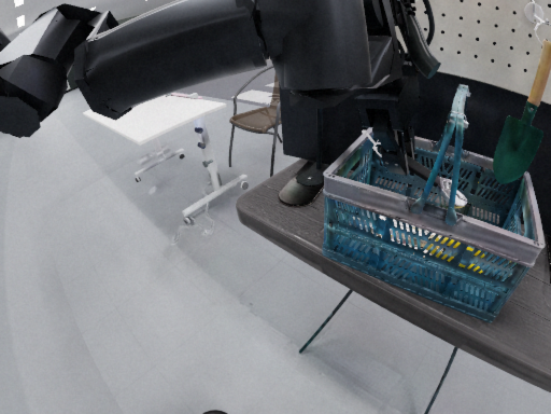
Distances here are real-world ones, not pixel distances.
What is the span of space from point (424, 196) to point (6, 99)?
403mm

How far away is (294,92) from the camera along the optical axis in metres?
0.214

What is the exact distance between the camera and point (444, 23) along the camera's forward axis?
0.324 meters

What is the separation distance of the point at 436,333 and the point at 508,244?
0.177 metres

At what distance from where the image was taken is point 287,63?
0.183 metres

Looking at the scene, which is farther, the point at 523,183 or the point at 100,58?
the point at 523,183

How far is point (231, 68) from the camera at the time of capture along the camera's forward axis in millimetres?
194

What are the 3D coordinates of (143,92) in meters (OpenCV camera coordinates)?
(-0.103, -0.090, 0.194)

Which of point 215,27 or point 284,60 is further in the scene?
point 284,60

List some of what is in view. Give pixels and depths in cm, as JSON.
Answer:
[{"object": "blue basket", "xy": [443, 289], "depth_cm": 33.7}, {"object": "chair", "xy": [257, 124], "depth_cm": 188.5}, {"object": "green garden trowel", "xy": [518, 141], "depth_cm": 28.3}]

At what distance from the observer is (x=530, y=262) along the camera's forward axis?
0.233 m

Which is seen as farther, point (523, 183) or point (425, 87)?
point (425, 87)

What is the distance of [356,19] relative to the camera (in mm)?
161

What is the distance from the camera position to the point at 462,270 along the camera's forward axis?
30.4cm

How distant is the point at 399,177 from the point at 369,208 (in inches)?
7.86

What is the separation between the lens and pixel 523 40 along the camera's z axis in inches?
10.13

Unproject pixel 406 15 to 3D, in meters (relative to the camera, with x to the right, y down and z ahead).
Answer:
(0.123, -0.180, 0.206)

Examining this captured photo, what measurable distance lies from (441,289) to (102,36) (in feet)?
1.577
